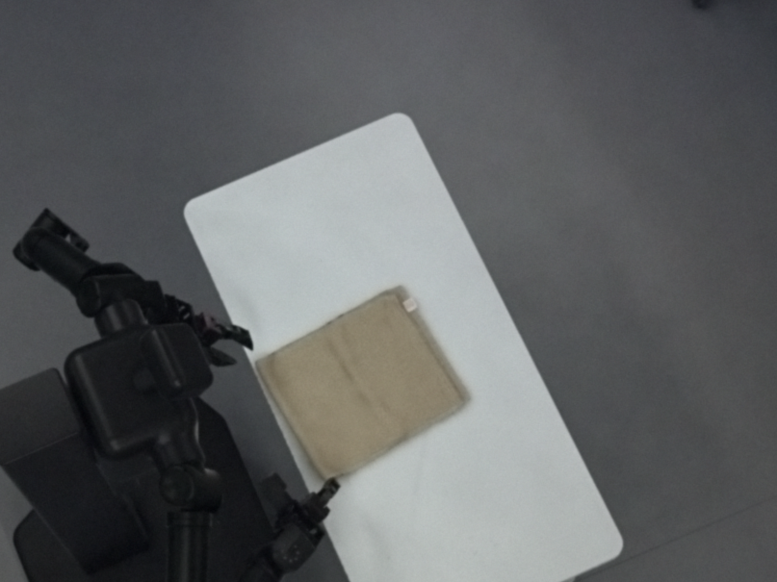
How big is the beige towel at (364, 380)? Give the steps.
Physical size ≈ 39.8 cm
Edge pixels: (288, 425), (435, 340)
Size in pixels = √((435 − 288)² + (425 − 340)²) = 170 px
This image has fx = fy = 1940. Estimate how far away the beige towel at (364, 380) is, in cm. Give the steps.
Depth = focal length × physical size ÷ size in pixels = 1940 × 39.8 ÷ 170 = 454.2 cm
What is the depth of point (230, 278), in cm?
460.3
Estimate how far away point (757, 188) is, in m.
5.472
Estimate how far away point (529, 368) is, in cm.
450.4
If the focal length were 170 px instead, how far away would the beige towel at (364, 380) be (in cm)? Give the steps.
Depth = focal length × physical size ÷ size in pixels = 170 × 39.8 ÷ 170 = 39.8 cm
